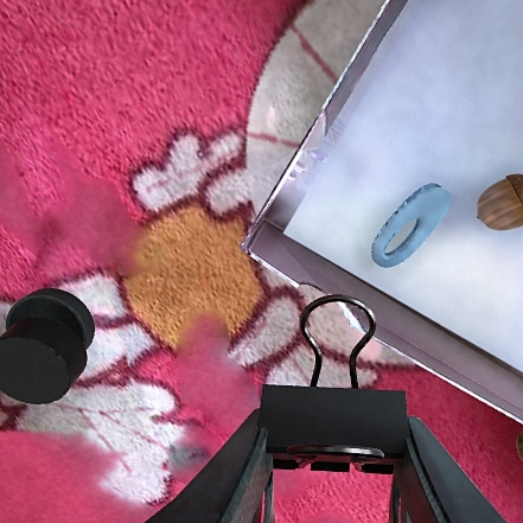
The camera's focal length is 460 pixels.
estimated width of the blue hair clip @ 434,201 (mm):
15
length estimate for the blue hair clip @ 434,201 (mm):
37
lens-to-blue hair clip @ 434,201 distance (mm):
156
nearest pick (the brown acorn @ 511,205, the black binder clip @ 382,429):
black binder clip
